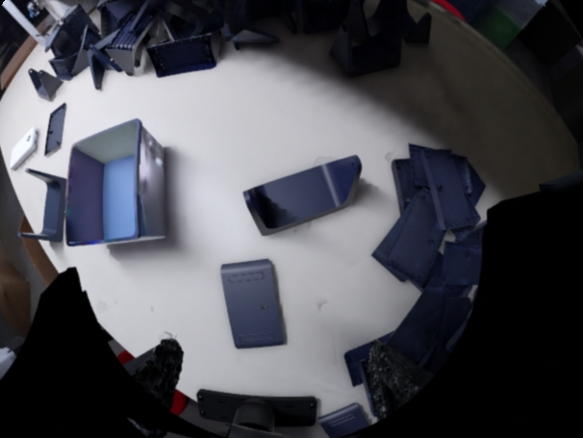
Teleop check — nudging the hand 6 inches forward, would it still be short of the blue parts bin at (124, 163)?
Yes.

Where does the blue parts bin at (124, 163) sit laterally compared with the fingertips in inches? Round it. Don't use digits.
Eleven inches to the left.

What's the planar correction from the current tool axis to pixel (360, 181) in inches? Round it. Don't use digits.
Five inches to the right, then one inch up.

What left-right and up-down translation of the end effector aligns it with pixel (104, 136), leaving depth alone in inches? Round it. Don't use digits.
Eleven inches to the left, then five inches up.

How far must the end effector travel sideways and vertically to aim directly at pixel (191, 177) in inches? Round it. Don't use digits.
Six inches to the left, then two inches up.

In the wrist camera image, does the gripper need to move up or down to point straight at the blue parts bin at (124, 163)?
Up.

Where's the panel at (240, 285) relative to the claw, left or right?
Left.

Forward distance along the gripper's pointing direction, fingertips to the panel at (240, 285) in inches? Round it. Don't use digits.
Eight inches.

